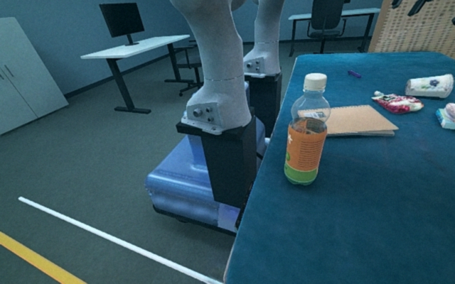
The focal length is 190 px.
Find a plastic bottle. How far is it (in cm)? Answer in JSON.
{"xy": [303, 149], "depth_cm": 32.7}
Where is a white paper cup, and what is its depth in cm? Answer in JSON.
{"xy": [418, 88], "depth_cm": 62.0}
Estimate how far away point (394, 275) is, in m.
0.253
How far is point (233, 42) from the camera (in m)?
0.439
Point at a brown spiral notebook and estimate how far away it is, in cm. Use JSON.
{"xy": [338, 124], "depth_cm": 52.6}
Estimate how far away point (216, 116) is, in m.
0.536
